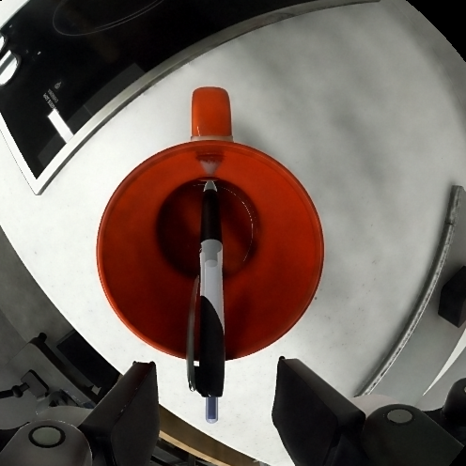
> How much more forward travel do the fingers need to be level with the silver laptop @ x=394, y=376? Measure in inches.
5.5 in forward.
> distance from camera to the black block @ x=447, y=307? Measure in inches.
Roughly 5.8 in from the viewpoint.
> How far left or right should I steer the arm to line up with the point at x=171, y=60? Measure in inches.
Something like 1.2 in left.
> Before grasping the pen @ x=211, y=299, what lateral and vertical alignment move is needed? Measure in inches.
Translate 0.0 in left and 1.2 in up.
